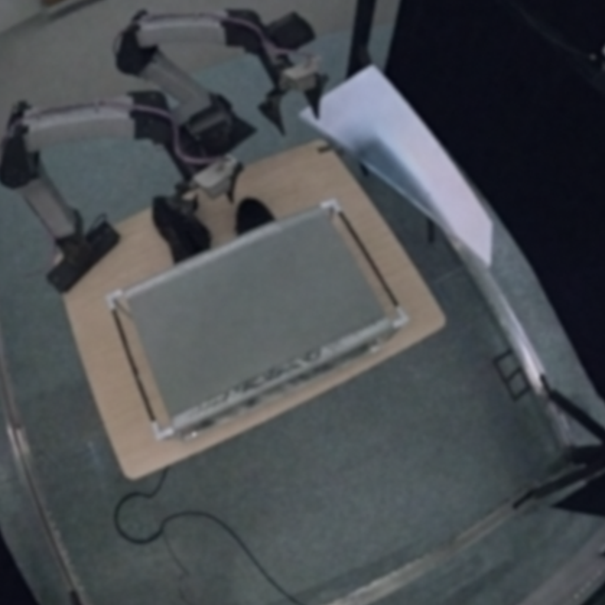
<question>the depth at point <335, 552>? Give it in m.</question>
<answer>1.23 metres</answer>
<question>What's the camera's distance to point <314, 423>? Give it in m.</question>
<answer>1.39 metres</answer>
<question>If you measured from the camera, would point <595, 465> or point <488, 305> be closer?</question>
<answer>point <595, 465></answer>
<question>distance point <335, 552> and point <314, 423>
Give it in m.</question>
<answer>0.48 metres</answer>
